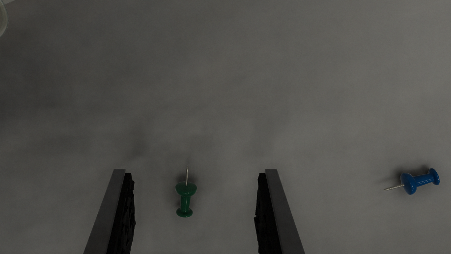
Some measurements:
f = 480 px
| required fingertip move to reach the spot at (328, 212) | 56 mm to the right, then 28 mm down, then 26 mm forward. |
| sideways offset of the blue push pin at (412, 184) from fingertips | 86 mm to the right. |
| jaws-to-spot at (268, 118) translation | 29 mm to the right, then 12 mm up, then 36 mm forward. |
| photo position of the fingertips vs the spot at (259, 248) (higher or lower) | Higher. |
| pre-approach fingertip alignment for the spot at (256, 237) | 26 mm to the right, then 40 mm down. |
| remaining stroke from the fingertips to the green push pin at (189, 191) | 21 mm. |
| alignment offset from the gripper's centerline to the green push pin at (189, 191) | 3 mm to the left, then 13 mm down. |
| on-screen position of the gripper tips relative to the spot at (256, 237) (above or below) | Above. |
